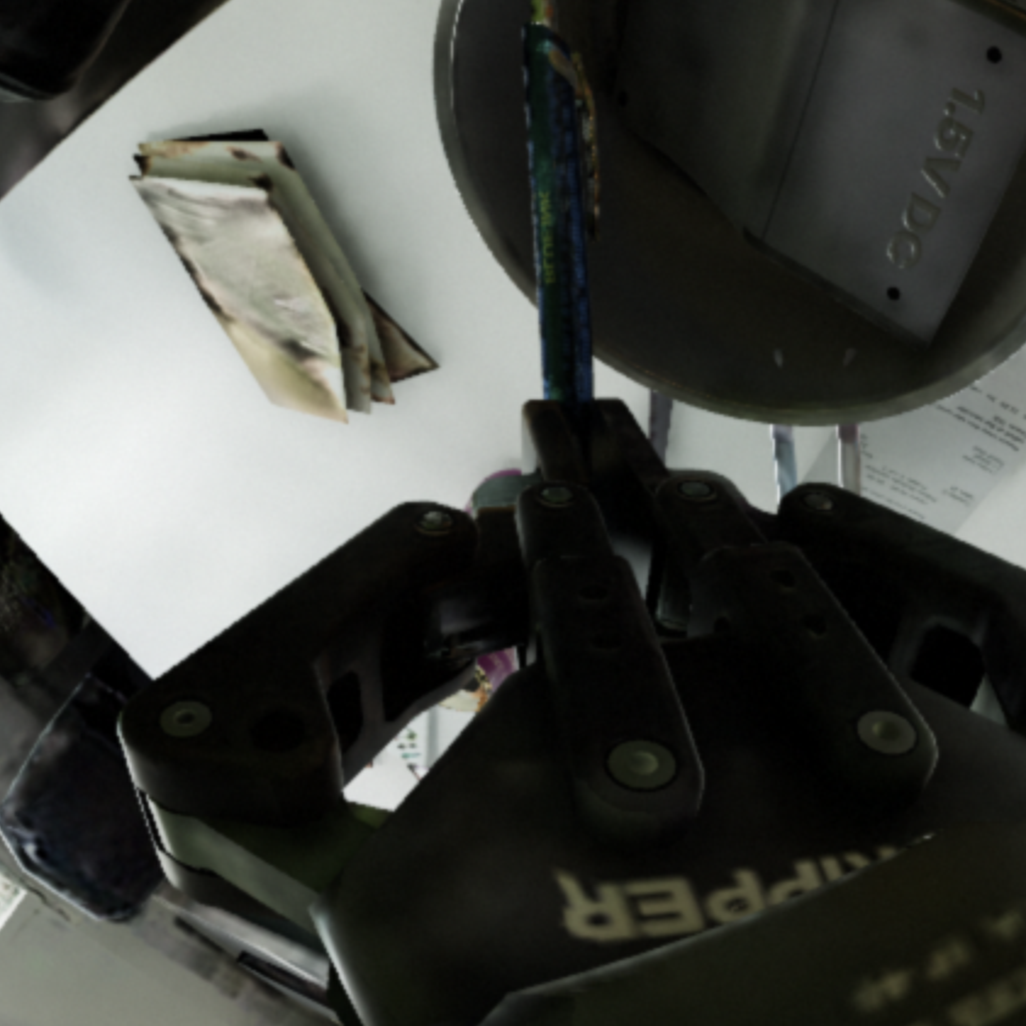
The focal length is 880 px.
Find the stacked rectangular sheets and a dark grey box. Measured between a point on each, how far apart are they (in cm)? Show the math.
Stacked rectangular sheets: pixel (293, 349), depth ≈ 46.0 cm
Dark grey box: pixel (829, 81), depth ≈ 19.9 cm
Difference in the image plane ≈ 18.0 cm
Depth difference = 46.0 - 19.9 = 26.1 cm
Distance = √(difference in the image plane² + depth difference²) = √(18.0² + 26.1²) = 31.7 cm
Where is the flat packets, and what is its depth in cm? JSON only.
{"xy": [215, 154], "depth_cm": 40.7}
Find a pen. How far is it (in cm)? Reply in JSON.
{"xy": [561, 259], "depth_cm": 16.6}
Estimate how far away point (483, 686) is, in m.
0.40
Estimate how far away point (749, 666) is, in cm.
9.3
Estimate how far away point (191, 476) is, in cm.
65.7
